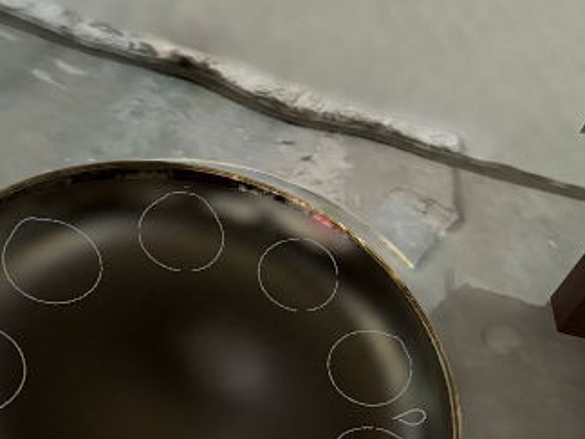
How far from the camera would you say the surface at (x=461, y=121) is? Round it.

76 cm

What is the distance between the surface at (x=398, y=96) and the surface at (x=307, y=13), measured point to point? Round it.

15 cm

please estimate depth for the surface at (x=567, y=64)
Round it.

93 cm

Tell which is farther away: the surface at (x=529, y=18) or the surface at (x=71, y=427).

the surface at (x=529, y=18)

